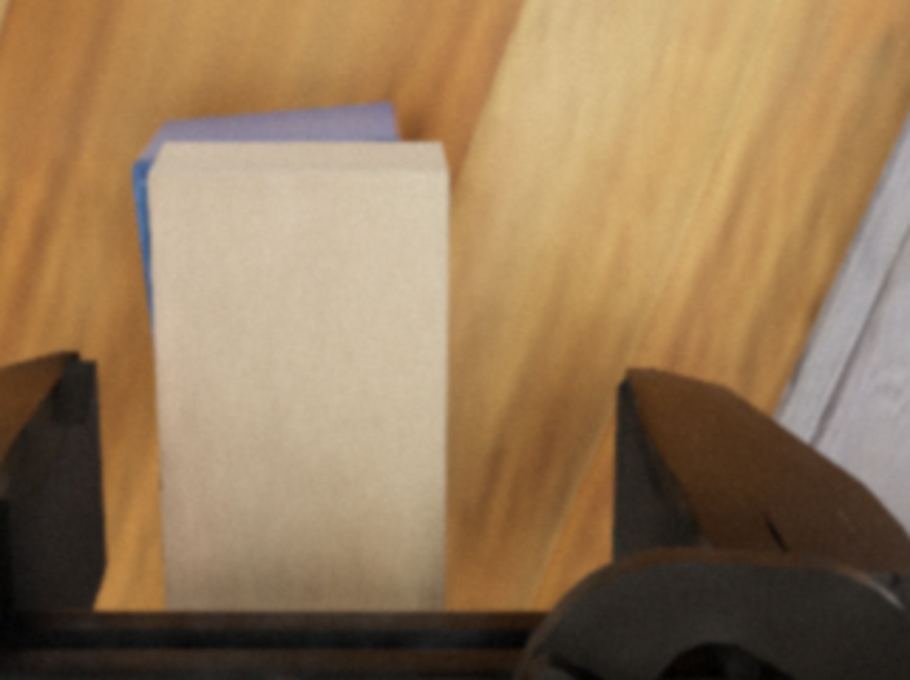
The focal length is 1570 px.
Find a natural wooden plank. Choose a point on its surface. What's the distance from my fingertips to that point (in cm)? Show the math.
Where the fingertips would meet: pixel (358, 465), depth ≈ 15.8 cm
Natural wooden plank: pixel (327, 313), depth ≈ 15.3 cm
Forward = object depth - fingertip depth = 15.3 - 15.8 = -0.5 cm
Right of the fingertips ≈ -0.3 cm
Down from the fingertips ≈ -1.6 cm
Straight-line distance = √(forward² + right² + down²) = √((-0.5)² + (-0.3)² + (-1.6)²) = 1.7 cm
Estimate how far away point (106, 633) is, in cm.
11.8
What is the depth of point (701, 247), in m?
0.199
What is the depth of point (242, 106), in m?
0.193
